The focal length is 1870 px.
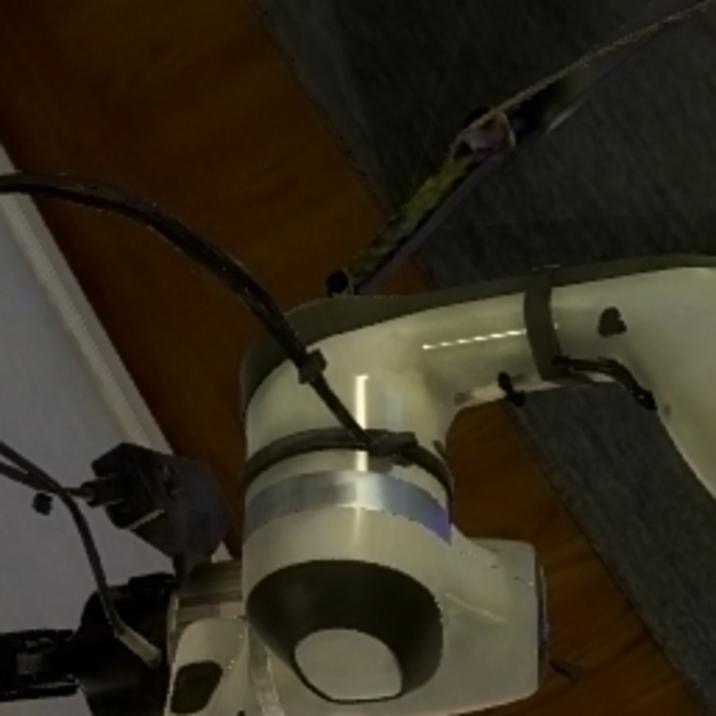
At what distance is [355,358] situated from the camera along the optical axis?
2.865ft

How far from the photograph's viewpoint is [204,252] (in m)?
0.79

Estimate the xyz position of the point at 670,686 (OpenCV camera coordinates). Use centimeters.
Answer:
(35.9, 37.8, 217.9)

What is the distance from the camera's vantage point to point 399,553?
82.6cm

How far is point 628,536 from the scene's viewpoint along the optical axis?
7.235ft

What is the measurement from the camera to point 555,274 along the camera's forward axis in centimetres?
84.8

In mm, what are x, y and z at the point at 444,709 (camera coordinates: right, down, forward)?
(42, 170, 915)

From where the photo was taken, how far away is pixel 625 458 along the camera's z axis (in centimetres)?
221.9

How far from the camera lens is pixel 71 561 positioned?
1.69m

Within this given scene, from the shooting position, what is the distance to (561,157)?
7.493ft

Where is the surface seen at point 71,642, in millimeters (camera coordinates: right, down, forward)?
(-144, 143, 941)

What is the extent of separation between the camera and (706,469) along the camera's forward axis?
76.1 cm
